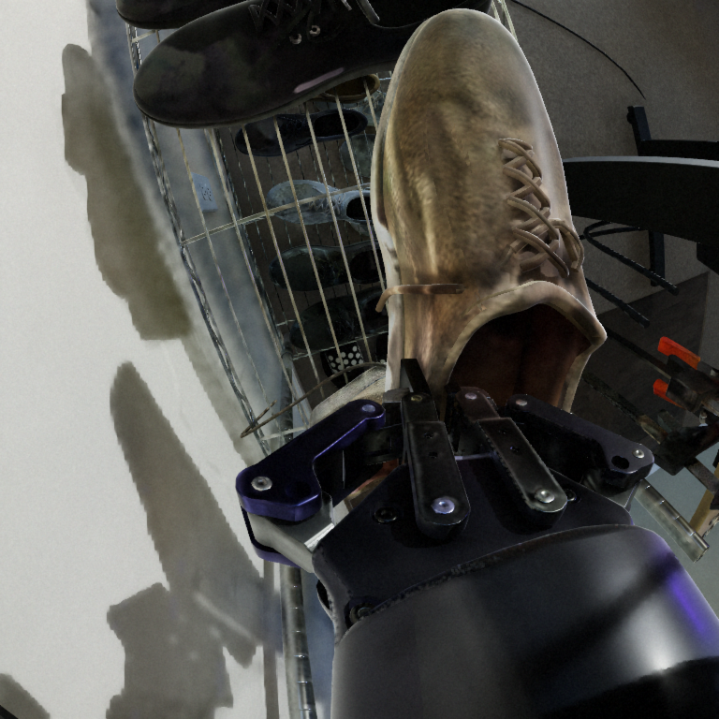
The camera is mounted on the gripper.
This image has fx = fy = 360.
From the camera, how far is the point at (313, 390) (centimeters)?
38
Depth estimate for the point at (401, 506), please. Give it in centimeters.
8
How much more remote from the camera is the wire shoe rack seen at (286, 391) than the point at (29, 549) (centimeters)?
56
